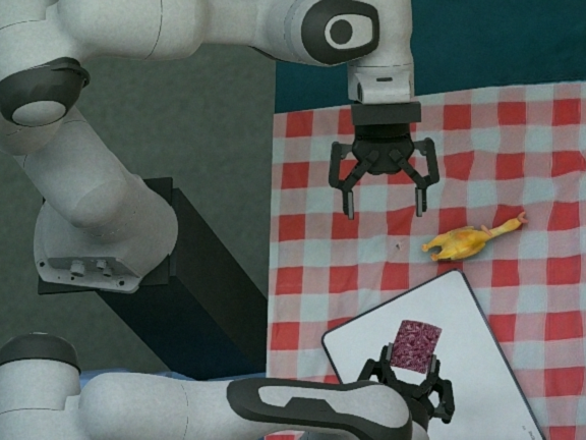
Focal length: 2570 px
Is the separation between the yellow rubber chicken at (468, 240) and the camera under 7 meters? Yes or no? yes
How far from the camera would you say the point at (496, 208) is? Tell me briefly. In camera coordinates, the point at (496, 208) has a depth of 3.72 meters.
How far does the point at (180, 431) lie from the point of view of this shot? Tell me briefly. In camera coordinates, the point at (180, 431) has a depth of 3.03 meters.
